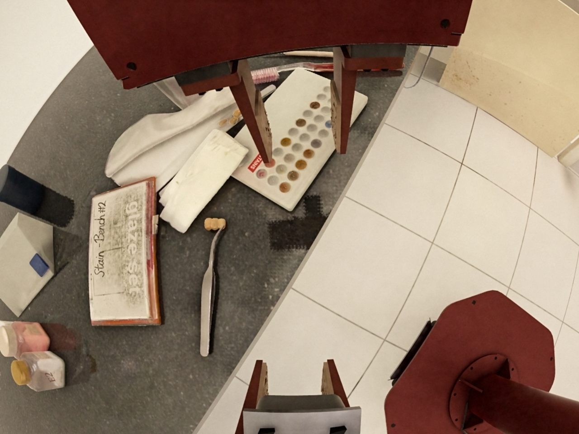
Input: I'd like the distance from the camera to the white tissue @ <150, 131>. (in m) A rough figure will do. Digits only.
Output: 0.28
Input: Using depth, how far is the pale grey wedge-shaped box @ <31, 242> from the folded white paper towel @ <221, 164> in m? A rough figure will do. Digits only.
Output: 0.27
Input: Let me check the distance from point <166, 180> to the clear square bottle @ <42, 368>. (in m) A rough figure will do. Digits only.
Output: 0.27
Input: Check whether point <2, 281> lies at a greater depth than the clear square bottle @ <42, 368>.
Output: yes
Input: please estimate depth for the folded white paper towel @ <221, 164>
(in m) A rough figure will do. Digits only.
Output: 0.26
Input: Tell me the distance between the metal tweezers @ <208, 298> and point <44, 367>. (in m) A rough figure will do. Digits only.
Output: 0.23
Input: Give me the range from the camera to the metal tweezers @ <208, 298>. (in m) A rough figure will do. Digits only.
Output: 0.23
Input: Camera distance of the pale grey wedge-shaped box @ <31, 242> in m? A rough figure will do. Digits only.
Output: 0.24
